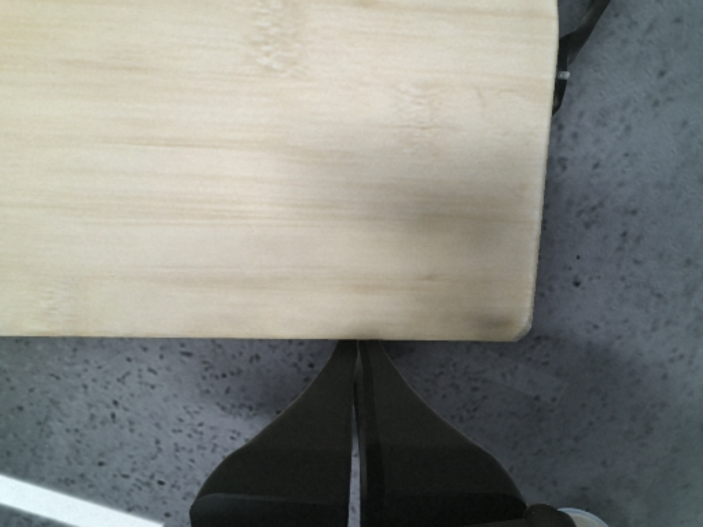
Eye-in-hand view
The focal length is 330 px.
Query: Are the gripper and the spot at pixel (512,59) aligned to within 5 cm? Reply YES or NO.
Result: NO.
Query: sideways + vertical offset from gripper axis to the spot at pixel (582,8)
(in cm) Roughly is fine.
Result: 8 right, then 12 up
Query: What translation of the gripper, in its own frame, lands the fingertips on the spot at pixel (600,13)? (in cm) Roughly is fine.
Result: 7 right, then 11 up, then 2 forward
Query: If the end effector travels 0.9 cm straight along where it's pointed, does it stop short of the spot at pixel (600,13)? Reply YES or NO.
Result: YES.
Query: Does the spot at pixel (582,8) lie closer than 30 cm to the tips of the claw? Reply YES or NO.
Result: YES.
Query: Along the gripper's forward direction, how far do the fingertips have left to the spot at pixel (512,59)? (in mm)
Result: 8
